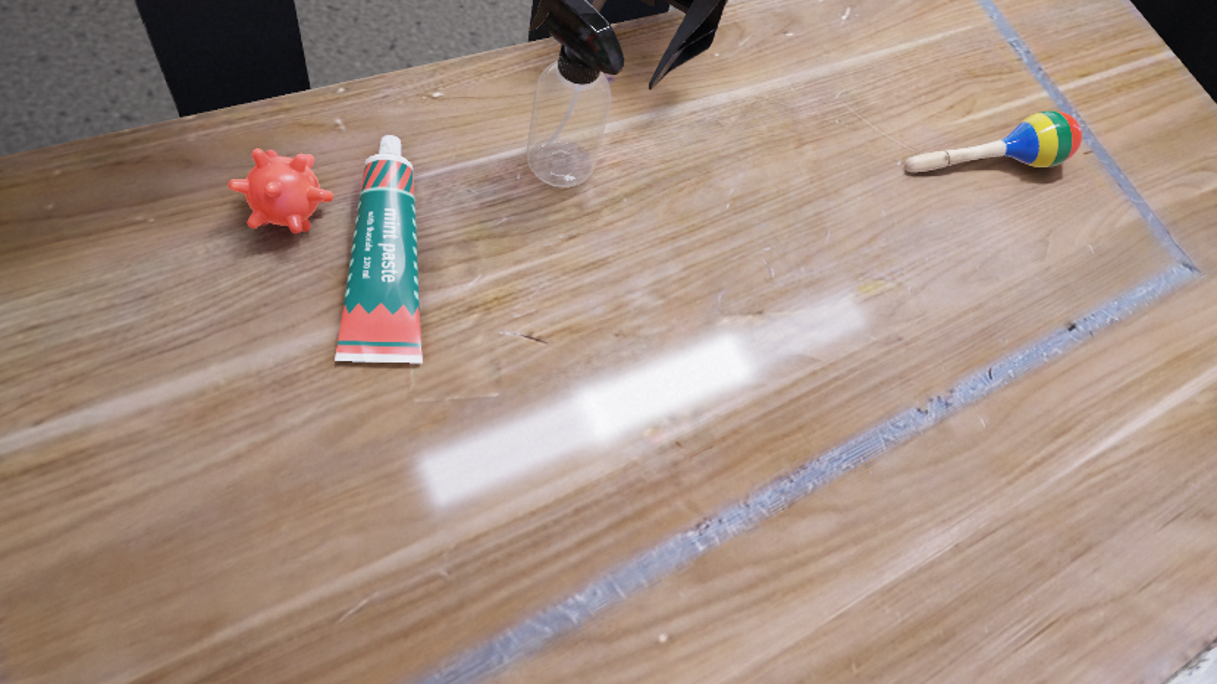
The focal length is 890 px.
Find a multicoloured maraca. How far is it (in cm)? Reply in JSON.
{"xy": [1041, 131], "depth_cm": 89.5}
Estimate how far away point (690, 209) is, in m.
0.796
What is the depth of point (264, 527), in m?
0.586
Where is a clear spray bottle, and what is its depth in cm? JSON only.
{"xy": [568, 141], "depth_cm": 70.7}
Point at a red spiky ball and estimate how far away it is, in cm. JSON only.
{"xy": [273, 184], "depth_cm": 63.3}
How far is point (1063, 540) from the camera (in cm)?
74.2
